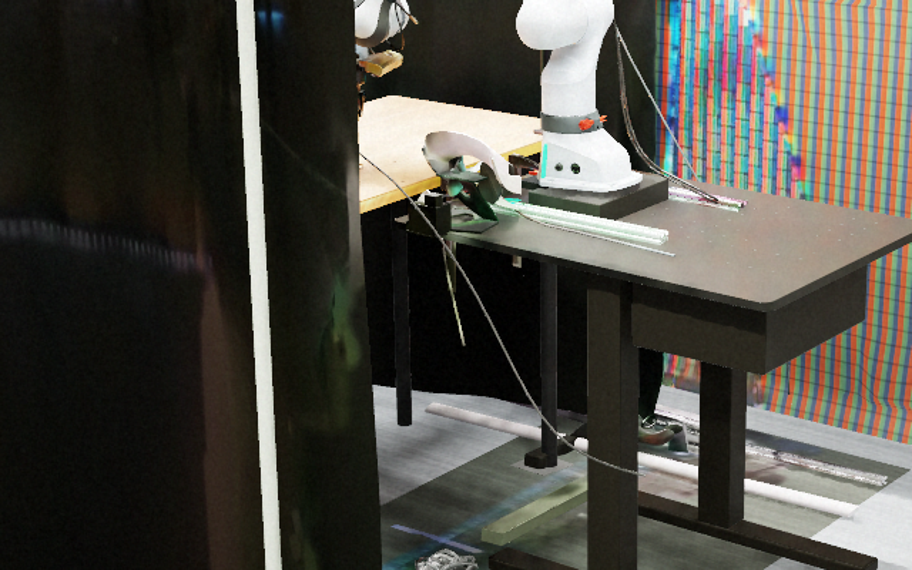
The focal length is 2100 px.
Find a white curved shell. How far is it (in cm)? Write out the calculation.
Position in the image: (441, 147)
Endpoints: (424, 137), (521, 192)
Apparent size = √((521 − 424)² + (192 − 137)²) = 112 px
True size ≈ 22.2 cm
Distance from the camera = focal length × true size / apparent size = 2100 × 22.2 / 112 = 416.2 cm
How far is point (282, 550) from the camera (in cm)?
414.3
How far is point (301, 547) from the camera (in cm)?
412.3
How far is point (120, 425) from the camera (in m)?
4.341
